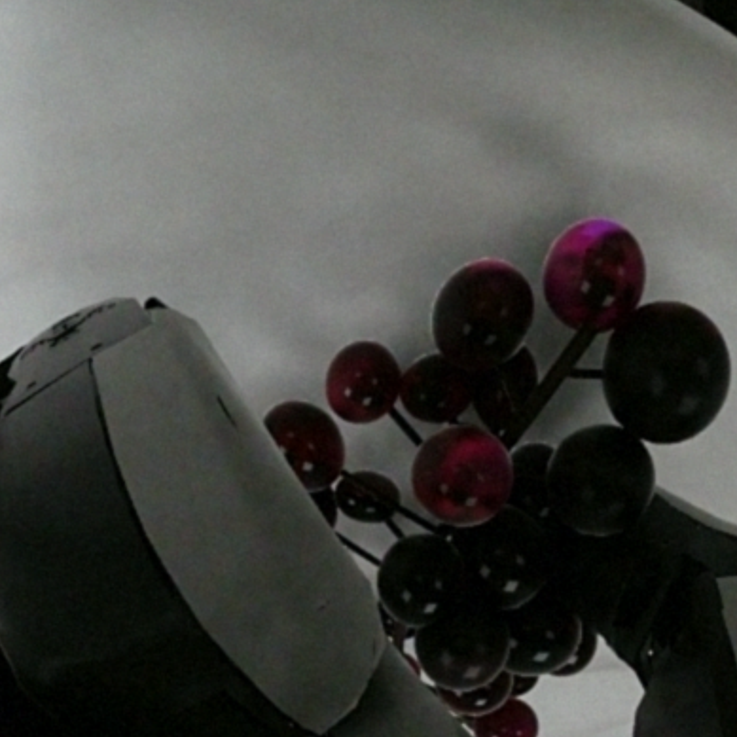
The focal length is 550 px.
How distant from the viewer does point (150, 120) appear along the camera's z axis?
0.116 meters

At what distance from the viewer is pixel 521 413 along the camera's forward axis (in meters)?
0.085

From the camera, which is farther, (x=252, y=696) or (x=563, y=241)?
(x=563, y=241)

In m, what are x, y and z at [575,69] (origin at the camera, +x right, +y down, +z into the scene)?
(0.044, -0.065, 0.102)

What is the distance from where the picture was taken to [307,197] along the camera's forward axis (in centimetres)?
11.9

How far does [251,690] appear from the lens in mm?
18

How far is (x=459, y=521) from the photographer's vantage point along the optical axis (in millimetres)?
81

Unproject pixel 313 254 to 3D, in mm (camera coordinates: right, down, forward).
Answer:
(-13, -26, 125)

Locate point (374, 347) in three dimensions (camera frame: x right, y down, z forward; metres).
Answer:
(0.001, -0.004, 0.100)

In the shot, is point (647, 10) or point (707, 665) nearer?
point (707, 665)

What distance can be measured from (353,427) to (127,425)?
0.120 metres

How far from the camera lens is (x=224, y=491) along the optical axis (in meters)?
0.021

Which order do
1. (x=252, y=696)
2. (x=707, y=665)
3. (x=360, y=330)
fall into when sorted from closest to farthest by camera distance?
(x=252, y=696) → (x=707, y=665) → (x=360, y=330)

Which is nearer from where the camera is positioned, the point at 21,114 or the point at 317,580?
the point at 317,580

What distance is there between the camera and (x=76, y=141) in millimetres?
121

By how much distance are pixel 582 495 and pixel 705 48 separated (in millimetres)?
114

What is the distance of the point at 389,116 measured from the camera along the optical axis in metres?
0.109

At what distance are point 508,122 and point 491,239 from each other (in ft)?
0.086

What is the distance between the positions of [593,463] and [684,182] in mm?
73

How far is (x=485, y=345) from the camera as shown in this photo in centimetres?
8.5

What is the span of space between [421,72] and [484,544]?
9.6cm

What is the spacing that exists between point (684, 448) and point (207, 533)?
0.149 m

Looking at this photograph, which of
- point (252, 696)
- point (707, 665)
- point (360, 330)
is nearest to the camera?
point (252, 696)
